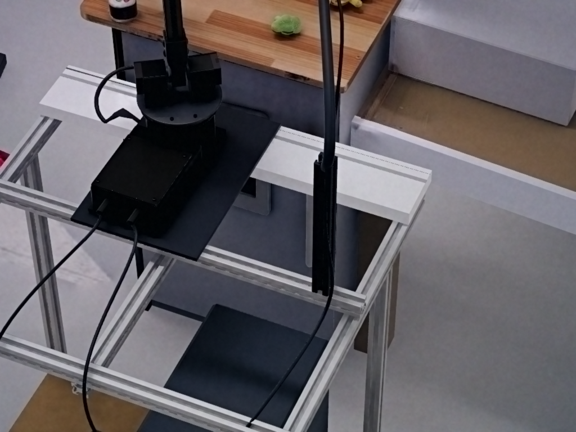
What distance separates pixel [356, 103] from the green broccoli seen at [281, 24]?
approx. 0.16 metres
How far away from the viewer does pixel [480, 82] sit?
approx. 2.36 metres
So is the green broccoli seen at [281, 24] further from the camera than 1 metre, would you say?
yes
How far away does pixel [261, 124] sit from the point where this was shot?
approx. 2.14 metres
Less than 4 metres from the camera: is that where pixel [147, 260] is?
yes
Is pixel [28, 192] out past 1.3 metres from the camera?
yes
